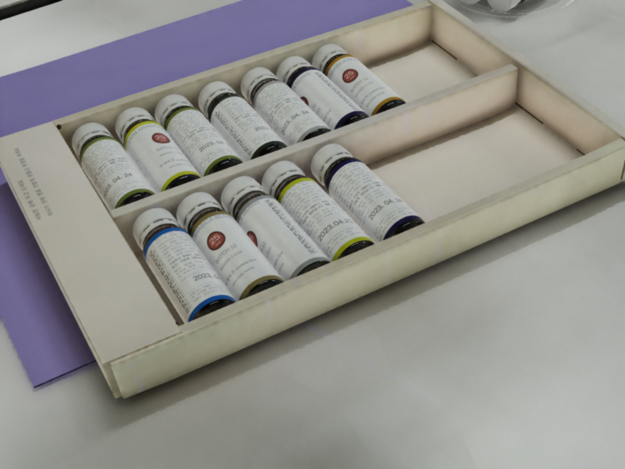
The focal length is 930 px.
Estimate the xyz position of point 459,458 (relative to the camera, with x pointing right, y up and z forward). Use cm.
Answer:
(5.8, -8.8, 36.6)

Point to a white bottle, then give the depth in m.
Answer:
(107, 168), 0.477 m

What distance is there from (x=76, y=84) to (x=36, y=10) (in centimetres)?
11.6

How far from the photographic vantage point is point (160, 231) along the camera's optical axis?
43.7cm

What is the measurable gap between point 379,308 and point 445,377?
0.05m

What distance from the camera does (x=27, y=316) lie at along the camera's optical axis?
0.44 m

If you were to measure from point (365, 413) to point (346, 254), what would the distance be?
7.4 centimetres

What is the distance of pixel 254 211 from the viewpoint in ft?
1.46

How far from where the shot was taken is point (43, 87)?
586 mm

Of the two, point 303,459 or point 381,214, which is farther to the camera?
point 381,214

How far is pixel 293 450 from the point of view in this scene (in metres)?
0.37

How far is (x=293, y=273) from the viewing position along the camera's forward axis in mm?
416

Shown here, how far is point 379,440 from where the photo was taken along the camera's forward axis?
375 mm

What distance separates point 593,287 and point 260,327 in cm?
15.6

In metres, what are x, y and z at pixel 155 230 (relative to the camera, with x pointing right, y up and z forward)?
(-0.074, 0.002, 0.439)

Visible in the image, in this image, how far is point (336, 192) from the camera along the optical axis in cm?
46.5

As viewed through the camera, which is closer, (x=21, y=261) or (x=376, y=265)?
(x=376, y=265)

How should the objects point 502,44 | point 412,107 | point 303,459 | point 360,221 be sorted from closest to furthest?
1. point 303,459
2. point 360,221
3. point 412,107
4. point 502,44
